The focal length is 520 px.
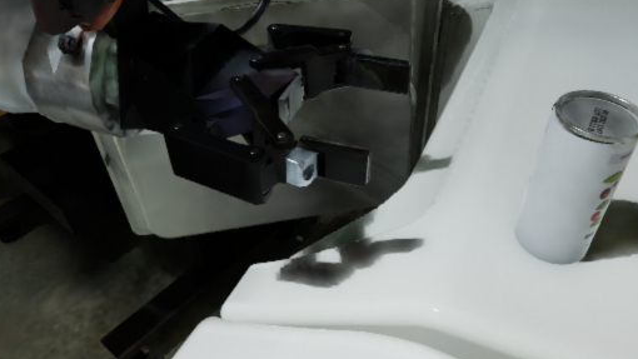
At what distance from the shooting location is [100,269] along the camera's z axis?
4.802 ft

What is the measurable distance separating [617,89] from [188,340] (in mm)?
382

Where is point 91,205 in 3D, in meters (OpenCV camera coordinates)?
(-0.552, 0.064, 1.265)

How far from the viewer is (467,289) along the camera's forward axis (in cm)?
26.9

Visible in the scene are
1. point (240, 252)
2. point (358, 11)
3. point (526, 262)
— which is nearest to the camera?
point (526, 262)

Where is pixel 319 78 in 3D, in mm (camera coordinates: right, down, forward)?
(0, -65, 331)

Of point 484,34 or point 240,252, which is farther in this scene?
point 240,252

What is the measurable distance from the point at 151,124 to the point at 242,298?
5.24 inches

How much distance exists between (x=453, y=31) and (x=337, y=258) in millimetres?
552

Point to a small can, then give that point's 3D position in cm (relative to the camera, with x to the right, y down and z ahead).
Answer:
(589,169), at (12.6, -0.5, 23.8)

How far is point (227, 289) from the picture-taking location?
4.581 ft

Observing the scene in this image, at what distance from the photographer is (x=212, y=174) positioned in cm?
26.1

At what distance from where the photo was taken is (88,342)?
1.292 m

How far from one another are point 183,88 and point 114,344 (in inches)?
39.96

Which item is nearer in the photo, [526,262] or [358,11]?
[526,262]

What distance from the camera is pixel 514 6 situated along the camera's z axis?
0.602 metres

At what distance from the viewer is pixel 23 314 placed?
1.360 m

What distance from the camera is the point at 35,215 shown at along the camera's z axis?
163.5 centimetres
